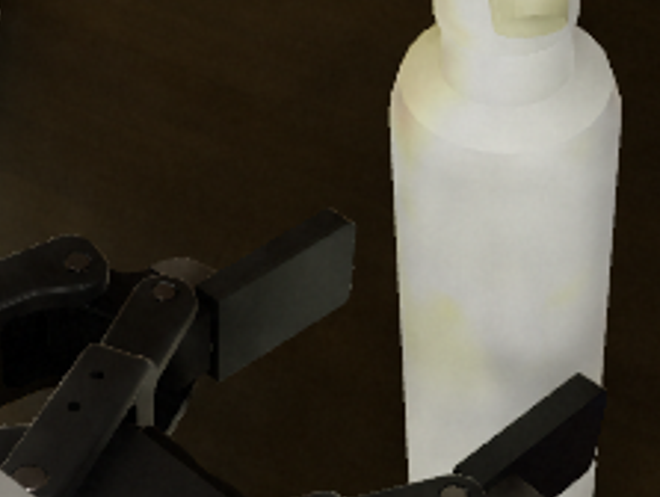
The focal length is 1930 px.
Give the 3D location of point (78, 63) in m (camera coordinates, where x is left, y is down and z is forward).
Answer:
(0.070, -0.052, 0.549)

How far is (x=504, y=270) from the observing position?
35.1cm

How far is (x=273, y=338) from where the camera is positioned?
0.39 m

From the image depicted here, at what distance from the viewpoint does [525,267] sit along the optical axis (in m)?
0.35

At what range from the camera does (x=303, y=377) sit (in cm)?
46.8

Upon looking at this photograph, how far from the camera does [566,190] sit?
33.9 cm

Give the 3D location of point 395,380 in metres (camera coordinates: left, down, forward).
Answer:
(-0.016, 0.032, 0.465)

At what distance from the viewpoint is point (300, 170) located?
1.692 feet

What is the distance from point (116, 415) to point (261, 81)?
0.22m

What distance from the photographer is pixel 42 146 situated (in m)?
0.53

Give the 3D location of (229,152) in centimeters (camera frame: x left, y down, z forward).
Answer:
(2.7, -2.6, 52.2)

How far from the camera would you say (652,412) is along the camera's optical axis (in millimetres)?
454

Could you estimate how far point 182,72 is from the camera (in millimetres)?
544
